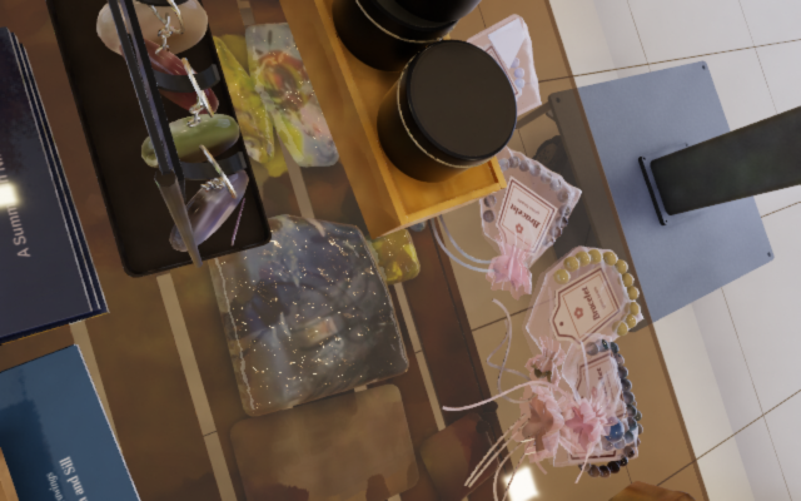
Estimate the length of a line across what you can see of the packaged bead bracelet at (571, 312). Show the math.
True size ≈ 5.8 cm
Opposite edges: (541, 273), (591, 338)
Size in pixels = √((591 - 541)² + (338 - 273)²) = 82 px
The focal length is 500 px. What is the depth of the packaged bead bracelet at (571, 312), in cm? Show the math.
Distance from the camera = focal length · true size / size in pixels = 500 · 5.8 / 82 = 35.4 cm
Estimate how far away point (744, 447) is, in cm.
161.1
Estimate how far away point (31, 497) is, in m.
0.234
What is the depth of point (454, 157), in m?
0.249
